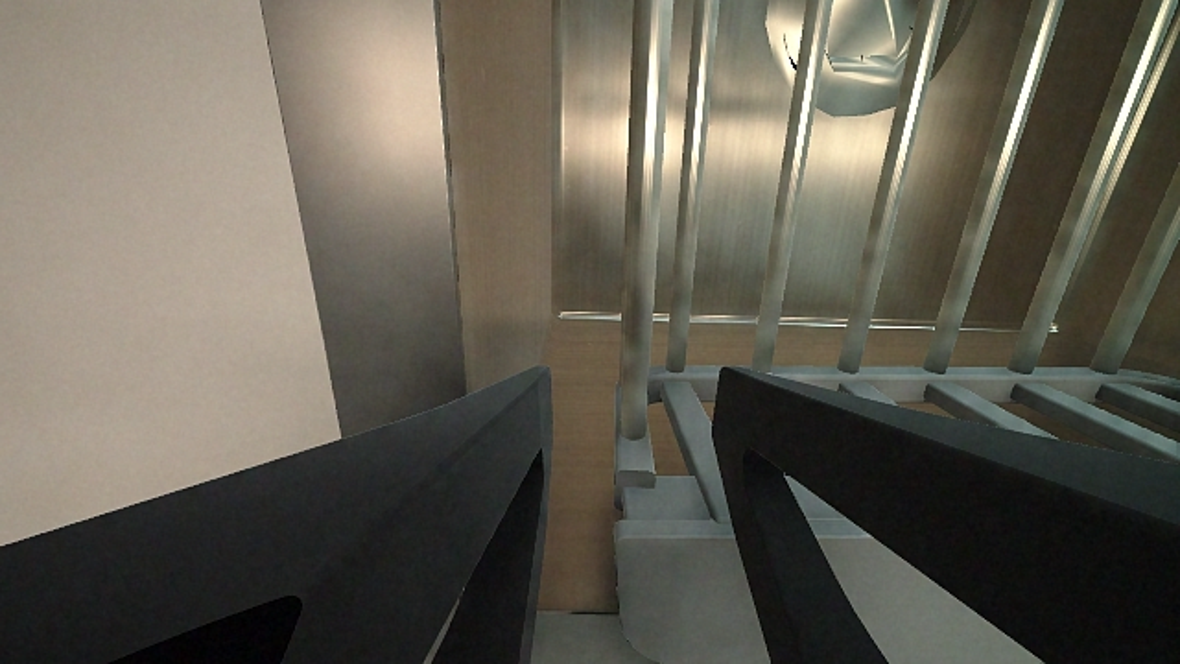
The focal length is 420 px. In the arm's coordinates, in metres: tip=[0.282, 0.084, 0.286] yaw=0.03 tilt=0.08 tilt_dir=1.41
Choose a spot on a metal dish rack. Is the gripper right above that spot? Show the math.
Metal dish rack: at (1053, 390)
Where the gripper would land: (596, 242)
Gap right in the picture ≈ 0.142 m
Gap up in the picture ≈ -0.026 m
Picture right, in the arm's axes = (cos(yaw), sin(yaw)) = (cos(0.03), sin(0.03)) = (1.000, 0.030)
Picture up, in the arm's axes = (-sin(yaw), cos(yaw)) = (-0.030, 1.000)
Move = gap right × picture right + gap up × picture up = 0.142 × (1.000, 0.030) + (-0.026) × (-0.030, 1.000) = (0.143, -0.022) m
Target = tip + move = (0.282, 0.084) + (0.143, -0.022) = (0.425, 0.062) m
Distance to move = √(0.143² + (-0.022)²) = 0.145 m
Lined up (within 0.02 m)? 0.145 ≥ 0.02, so no
